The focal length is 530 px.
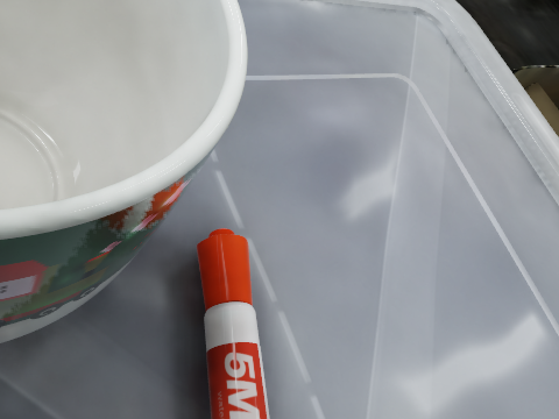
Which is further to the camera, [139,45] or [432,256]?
[432,256]

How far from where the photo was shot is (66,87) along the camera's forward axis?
6.88 inches

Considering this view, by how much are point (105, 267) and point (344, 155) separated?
0.541 feet

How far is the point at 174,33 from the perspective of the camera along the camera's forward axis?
145mm

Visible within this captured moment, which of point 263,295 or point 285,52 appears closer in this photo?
point 263,295

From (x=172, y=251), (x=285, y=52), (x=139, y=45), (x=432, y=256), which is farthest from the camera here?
(x=285, y=52)

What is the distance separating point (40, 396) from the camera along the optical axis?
14.3 cm

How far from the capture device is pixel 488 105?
324 mm

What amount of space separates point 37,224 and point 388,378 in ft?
0.520

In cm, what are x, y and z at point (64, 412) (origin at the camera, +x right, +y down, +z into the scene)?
(-5.9, 5.6, 14.4)

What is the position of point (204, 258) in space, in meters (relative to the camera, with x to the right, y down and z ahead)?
(-0.025, 0.017, 0.178)

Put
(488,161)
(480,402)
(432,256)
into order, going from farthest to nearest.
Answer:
(488,161)
(432,256)
(480,402)

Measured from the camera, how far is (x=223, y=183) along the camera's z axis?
0.216 meters

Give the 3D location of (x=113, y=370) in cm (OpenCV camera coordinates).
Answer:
(-4.9, 4.8, 15.6)

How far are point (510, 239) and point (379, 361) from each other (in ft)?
0.367

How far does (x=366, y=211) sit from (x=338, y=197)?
0.58 inches

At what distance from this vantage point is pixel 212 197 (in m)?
0.210

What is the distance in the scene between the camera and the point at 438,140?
11.28 inches

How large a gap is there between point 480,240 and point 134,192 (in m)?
0.214

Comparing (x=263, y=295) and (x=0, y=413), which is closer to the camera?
(x=0, y=413)

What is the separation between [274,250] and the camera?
0.685 ft

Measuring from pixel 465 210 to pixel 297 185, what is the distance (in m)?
0.092

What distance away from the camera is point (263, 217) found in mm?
216
